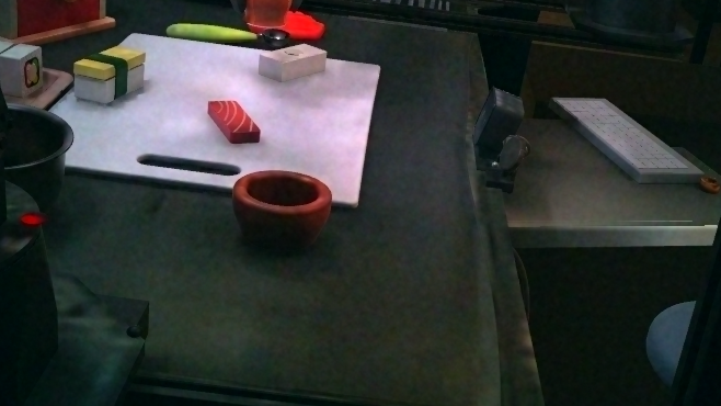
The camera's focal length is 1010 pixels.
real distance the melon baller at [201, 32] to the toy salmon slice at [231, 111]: 25.6 cm
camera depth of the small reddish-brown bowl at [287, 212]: 67.2 cm
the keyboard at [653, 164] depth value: 159.4 cm
